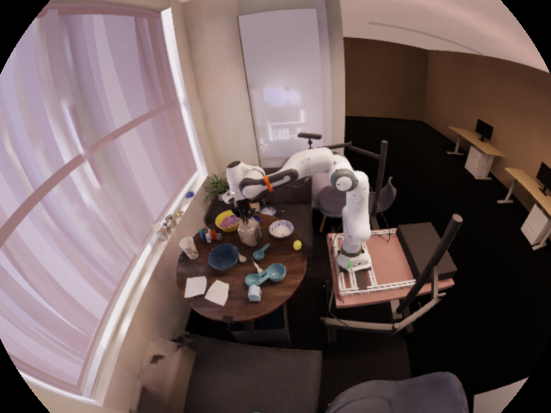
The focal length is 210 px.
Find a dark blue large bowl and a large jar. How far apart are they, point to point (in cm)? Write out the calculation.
Dark blue large bowl: at (225, 253), depth ≈ 116.6 cm
Large jar: at (249, 231), depth ≈ 112.9 cm
Difference across the image ≈ 19.8 cm
Depth difference = 116.6 - 112.9 = 3.7 cm
Straight-line distance = √(difference across the image² + depth difference²) = √(19.8² + 3.7²) = 20.1 cm
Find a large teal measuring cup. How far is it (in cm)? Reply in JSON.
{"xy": [274, 268], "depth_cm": 103.9}
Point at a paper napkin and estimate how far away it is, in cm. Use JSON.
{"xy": [217, 294], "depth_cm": 96.7}
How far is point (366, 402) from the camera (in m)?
0.838
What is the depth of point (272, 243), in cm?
120.4
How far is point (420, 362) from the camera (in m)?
1.198
